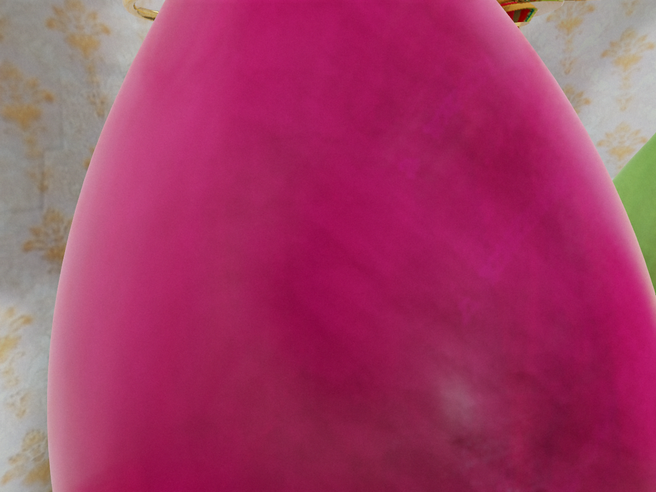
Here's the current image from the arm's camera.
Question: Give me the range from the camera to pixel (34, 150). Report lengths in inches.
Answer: 15.0 in.

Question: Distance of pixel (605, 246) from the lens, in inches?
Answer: 1.3 in, roughly.

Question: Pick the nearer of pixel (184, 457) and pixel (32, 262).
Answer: Going with pixel (184, 457).

